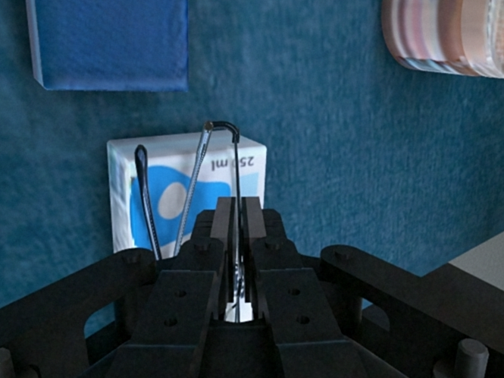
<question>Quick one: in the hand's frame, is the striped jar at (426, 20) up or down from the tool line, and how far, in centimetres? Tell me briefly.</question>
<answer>Move 7.6 centimetres up.</answer>
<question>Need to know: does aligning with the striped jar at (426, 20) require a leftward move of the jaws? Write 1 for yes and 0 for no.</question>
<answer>0</answer>
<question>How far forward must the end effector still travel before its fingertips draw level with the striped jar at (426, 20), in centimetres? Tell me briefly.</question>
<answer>10.6 centimetres along the approach axis.</answer>
